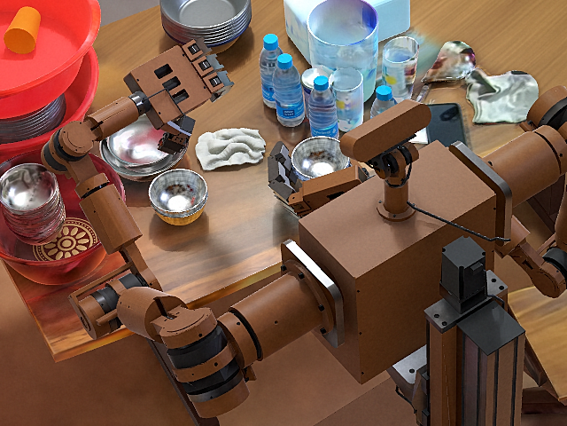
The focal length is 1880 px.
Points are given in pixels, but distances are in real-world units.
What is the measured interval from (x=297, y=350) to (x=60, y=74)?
1093mm

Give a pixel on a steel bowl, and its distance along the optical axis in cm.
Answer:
(169, 188), 384.7 cm

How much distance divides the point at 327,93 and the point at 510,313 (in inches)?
23.97

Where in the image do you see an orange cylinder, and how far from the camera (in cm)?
(15, 35), 401.5 cm

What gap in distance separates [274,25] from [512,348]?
1.367 meters

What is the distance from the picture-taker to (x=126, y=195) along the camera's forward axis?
3.895 metres

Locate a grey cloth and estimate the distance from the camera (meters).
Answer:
[497, 97], 3.999 meters

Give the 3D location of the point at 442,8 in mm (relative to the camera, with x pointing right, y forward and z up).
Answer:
(355, 4204, 456)

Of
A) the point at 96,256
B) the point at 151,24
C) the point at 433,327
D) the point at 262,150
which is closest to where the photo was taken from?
the point at 433,327

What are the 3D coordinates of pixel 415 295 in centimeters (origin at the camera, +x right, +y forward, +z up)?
(22.5, 319.1, -13.9)

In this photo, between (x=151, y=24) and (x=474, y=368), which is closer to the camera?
(x=474, y=368)

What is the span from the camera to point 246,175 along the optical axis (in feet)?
12.832

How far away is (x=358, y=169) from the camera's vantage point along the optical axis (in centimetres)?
365.1

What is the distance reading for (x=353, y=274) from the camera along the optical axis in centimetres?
305.2

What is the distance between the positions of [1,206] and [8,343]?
93.2 cm

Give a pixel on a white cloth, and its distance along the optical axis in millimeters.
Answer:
[226,151], 3929 millimeters

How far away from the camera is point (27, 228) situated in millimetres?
3735

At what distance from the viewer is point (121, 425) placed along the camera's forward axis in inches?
173.94

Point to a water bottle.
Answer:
(283, 89)

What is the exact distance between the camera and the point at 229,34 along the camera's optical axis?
4076mm

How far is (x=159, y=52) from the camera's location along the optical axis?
416.8cm

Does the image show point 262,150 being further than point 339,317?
Yes
